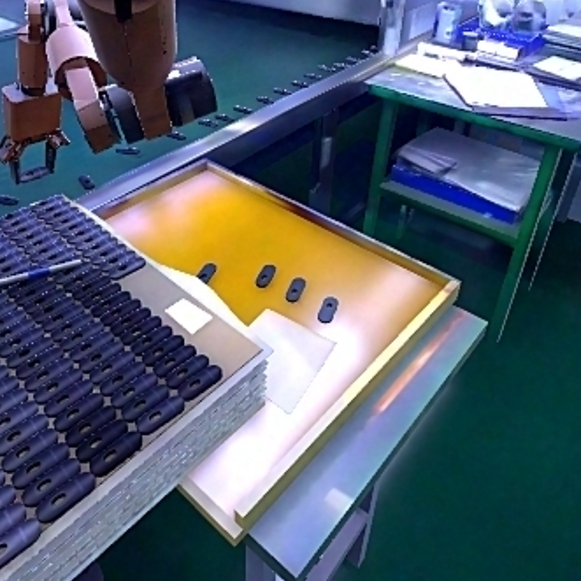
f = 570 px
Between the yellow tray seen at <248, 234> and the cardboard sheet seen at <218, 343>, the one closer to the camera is the cardboard sheet.
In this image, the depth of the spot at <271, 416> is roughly 30 inches.
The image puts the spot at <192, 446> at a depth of 27 inches.
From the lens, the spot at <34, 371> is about 26 inches away.
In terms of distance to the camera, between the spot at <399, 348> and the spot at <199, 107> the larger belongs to the spot at <399, 348>.
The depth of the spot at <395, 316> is 36 inches.
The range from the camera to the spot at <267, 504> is 27 inches.
